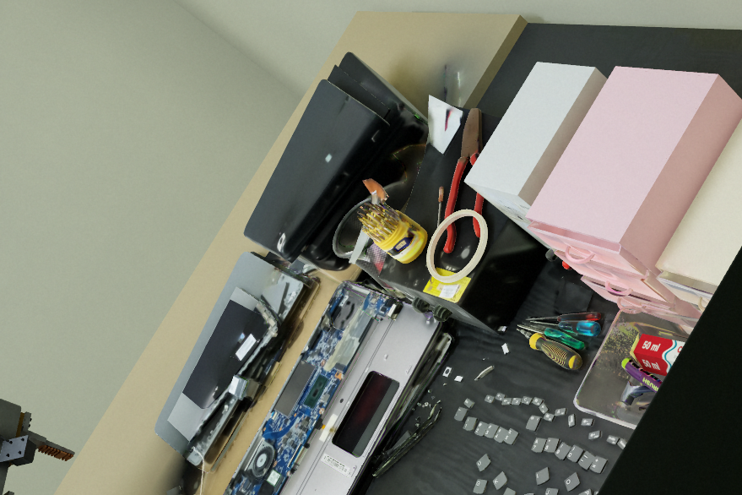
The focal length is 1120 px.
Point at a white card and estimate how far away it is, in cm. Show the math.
Position in the image: (446, 117)
Endpoints: (430, 140), (448, 104)
Size in the image = sqrt((448 - 430)^2 + (140 - 104)^2) = 40 px
Actual size ≈ 5.4 cm
Depth = focal length * actual size / size in the image = 1120 * 5.4 / 40 = 151.2 cm
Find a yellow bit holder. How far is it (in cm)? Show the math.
Position in the image: (400, 241)
Endpoints: (383, 250), (407, 216)
Size in the image = sqrt((407 - 383)^2 + (250 - 216)^2) = 42 px
Actual size ≈ 4.9 cm
Depth = focal length * actual size / size in the image = 1120 * 4.9 / 42 = 130.7 cm
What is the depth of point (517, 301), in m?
1.254
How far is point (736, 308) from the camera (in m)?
0.518
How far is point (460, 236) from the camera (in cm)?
126.9
